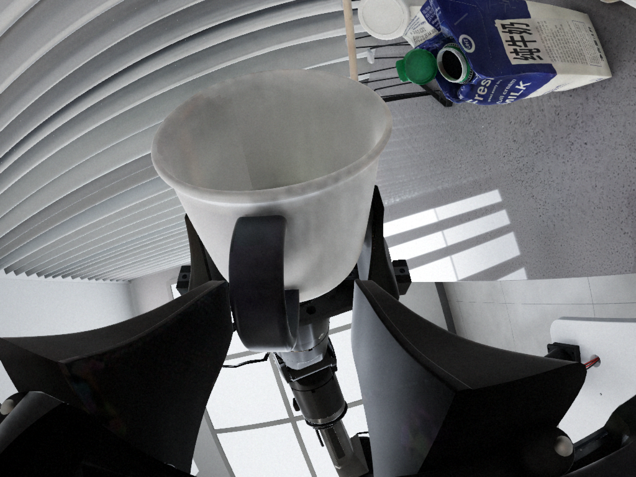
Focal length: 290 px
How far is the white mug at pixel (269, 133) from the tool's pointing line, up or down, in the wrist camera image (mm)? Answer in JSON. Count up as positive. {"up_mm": 61}
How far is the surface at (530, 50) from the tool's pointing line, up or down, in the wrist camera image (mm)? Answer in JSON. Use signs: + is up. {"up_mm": 144}
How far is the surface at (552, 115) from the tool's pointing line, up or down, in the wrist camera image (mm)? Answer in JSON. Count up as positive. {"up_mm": 120}
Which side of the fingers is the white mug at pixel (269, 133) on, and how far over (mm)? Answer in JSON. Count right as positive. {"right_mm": -18}
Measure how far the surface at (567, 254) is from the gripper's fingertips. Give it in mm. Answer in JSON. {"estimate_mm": 395}
